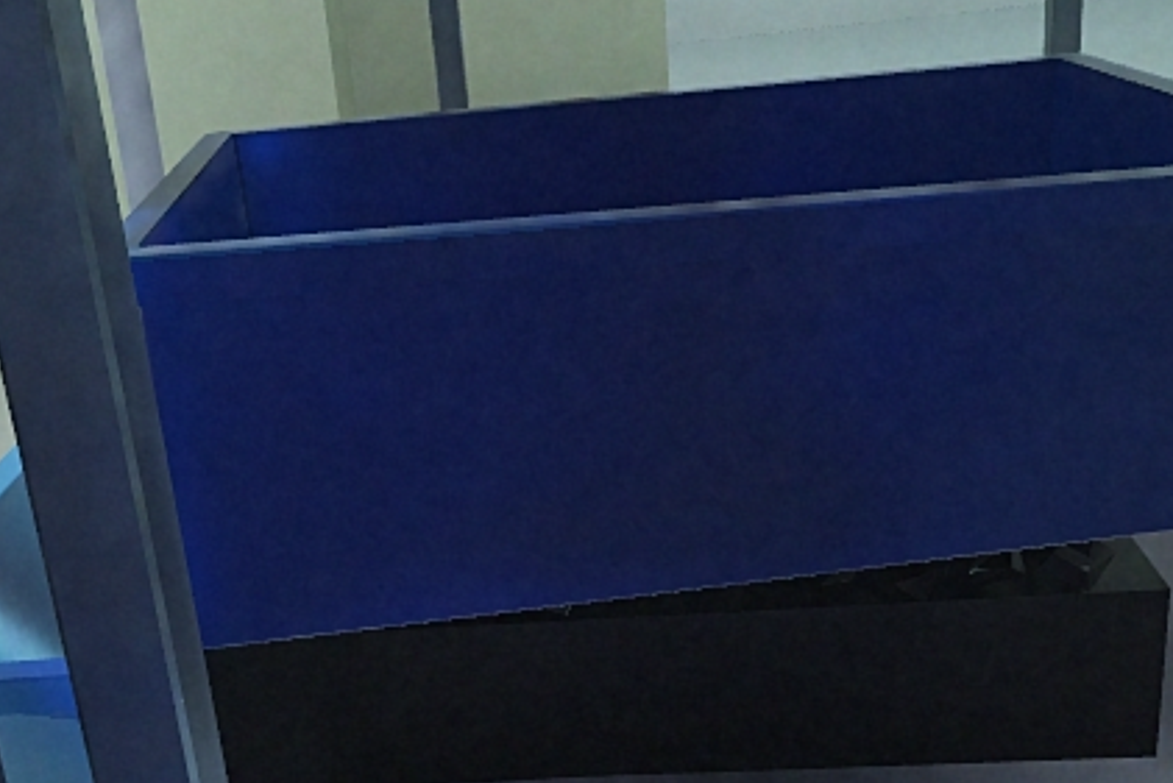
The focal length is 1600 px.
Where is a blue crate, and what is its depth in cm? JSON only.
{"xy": [658, 419], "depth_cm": 53.0}
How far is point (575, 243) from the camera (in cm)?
49.0
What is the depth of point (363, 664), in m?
0.688
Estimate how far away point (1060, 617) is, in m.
0.641
